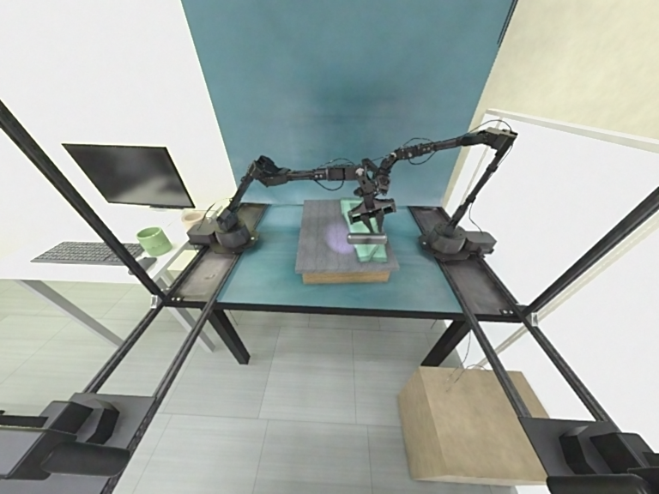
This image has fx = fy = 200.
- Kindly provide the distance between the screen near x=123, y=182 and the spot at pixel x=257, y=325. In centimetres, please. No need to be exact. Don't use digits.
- One hundred eleven centimetres.
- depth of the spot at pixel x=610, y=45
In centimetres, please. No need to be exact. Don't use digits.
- Ninety-one centimetres.
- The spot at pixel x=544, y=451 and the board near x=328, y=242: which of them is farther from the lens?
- The board near x=328, y=242.
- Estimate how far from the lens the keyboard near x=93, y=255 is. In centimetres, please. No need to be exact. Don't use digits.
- Eighty-six centimetres.
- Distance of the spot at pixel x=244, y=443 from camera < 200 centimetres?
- Yes.
